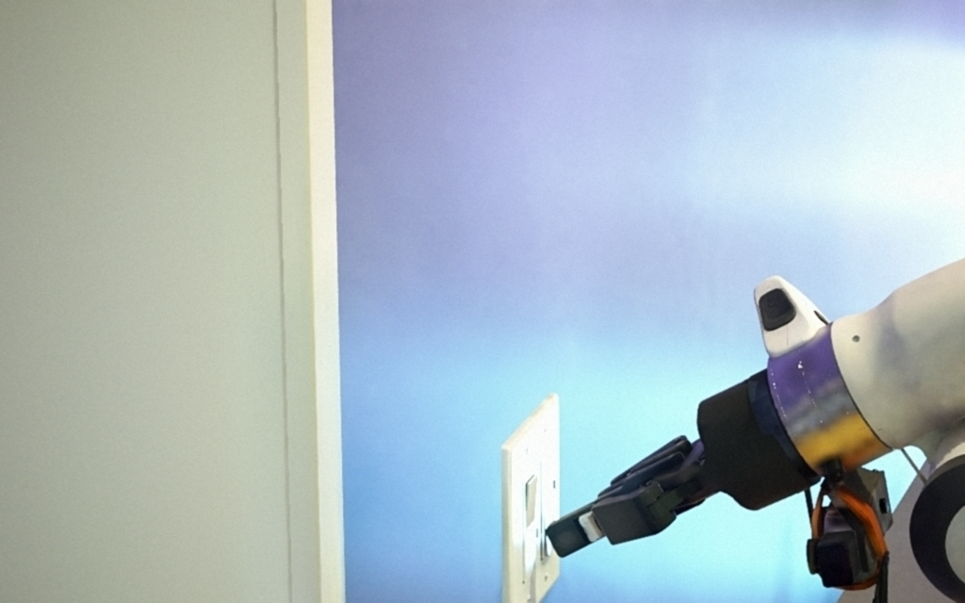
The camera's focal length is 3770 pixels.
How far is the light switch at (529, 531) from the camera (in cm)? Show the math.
Real size ~ 6.3 cm
Endpoints: (528, 575), (532, 477)
Size in the image = sqrt((532 - 528)**2 + (575 - 477)**2) = 98 px
Depth = focal length * real size / size in the image = 3770 * 6.3 / 98 = 242.4 cm
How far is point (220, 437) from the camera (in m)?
1.93
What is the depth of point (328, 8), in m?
1.89
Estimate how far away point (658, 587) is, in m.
2.79
